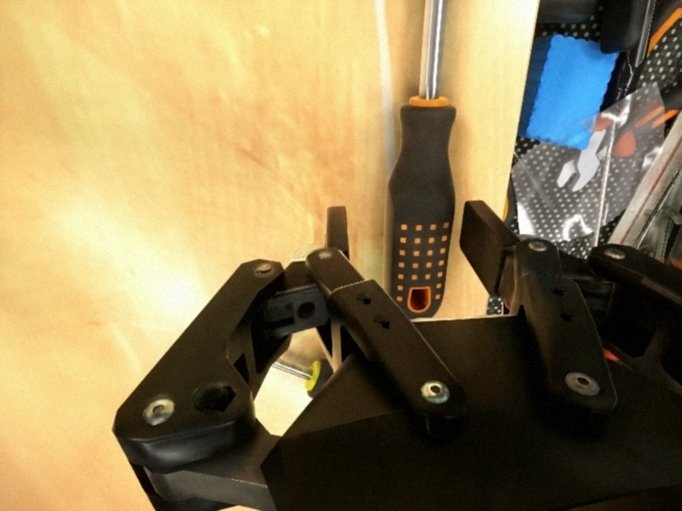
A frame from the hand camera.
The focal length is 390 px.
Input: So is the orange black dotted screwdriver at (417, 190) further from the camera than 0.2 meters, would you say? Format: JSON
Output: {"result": false}
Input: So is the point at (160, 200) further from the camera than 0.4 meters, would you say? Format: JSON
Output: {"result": false}
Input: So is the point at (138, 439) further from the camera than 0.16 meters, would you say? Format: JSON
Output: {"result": false}
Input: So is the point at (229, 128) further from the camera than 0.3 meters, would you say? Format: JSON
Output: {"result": false}
